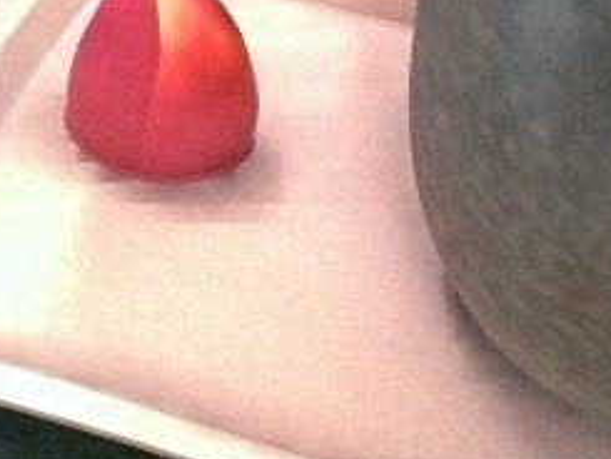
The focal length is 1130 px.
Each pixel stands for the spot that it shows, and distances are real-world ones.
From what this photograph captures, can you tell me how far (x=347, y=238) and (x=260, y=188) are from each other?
2.2 centimetres

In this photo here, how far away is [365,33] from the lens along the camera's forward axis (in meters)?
0.281

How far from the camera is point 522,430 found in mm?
211

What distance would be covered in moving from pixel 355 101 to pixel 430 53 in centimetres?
8.4

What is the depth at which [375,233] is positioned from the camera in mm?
237

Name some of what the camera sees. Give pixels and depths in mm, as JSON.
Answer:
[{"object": "red fruit", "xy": [165, 71], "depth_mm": 216}]

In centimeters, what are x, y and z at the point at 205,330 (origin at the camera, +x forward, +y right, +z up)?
(21.4, -1.9, -1.9)

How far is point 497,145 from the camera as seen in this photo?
166mm

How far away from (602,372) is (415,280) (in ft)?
0.182

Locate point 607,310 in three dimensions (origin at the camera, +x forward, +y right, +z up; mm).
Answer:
(168, 44, -12)

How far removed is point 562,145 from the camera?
15.4cm

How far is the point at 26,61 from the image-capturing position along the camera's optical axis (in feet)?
0.818

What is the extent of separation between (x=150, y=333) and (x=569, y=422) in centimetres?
7.9

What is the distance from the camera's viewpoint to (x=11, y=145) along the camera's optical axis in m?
0.236

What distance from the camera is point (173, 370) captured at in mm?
207
